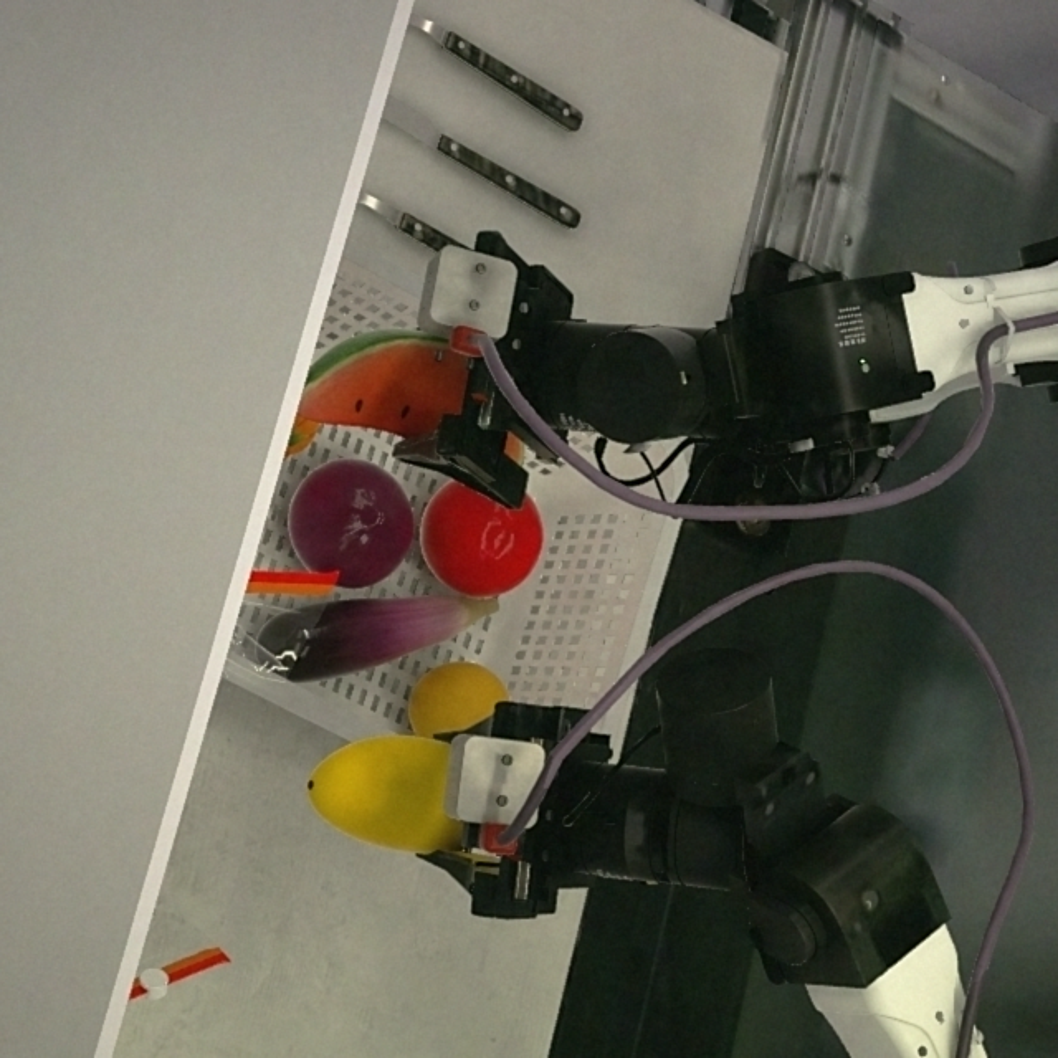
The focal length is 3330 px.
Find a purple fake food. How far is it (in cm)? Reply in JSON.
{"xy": [344, 506], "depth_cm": 196.8}
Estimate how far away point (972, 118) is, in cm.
237.1
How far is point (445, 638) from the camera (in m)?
2.035
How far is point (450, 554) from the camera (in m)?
2.016
